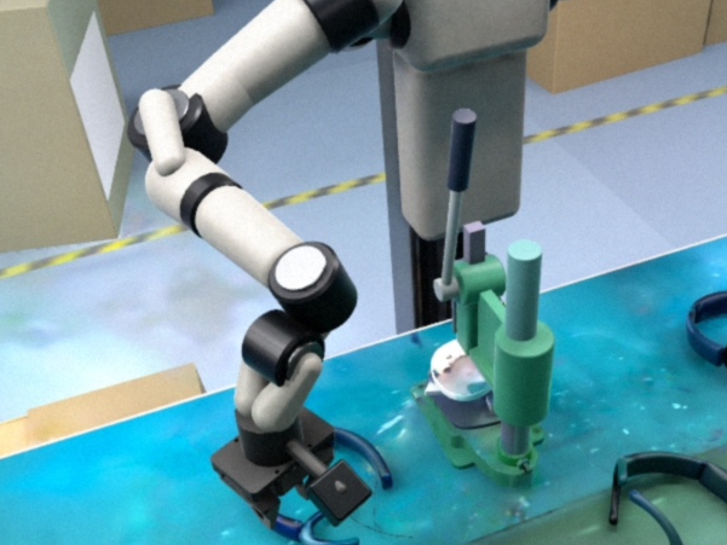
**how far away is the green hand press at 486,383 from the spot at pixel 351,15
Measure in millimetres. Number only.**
443

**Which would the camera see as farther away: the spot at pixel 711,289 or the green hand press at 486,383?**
spot at pixel 711,289

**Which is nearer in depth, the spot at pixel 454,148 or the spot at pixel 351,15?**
spot at pixel 454,148

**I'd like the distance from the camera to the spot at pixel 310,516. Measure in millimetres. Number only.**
1015

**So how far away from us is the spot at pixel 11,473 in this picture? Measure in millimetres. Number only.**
1104

